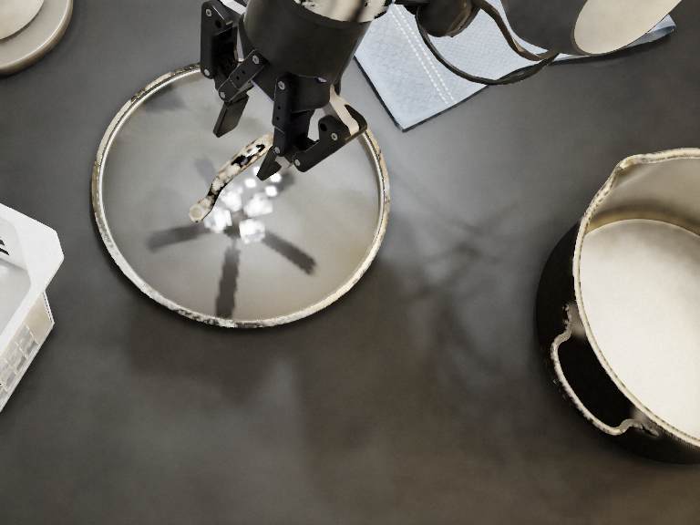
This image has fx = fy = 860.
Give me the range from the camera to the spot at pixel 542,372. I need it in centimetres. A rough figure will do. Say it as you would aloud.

Seventy-four centimetres

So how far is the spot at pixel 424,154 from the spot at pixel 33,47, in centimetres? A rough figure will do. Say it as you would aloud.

Thirty-six centimetres

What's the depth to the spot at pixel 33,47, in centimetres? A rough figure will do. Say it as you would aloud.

Seventy-five centimetres

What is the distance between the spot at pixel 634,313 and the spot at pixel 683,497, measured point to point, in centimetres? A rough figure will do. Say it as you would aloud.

Sixteen centimetres

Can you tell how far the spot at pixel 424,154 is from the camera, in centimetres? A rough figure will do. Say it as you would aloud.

Seventy-nine centimetres

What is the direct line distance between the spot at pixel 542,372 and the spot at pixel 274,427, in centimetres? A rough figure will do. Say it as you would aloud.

Twenty-three centimetres

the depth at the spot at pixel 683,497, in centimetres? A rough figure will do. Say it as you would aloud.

Seventy-two centimetres

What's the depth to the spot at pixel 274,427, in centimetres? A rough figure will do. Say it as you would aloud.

Sixty-eight centimetres

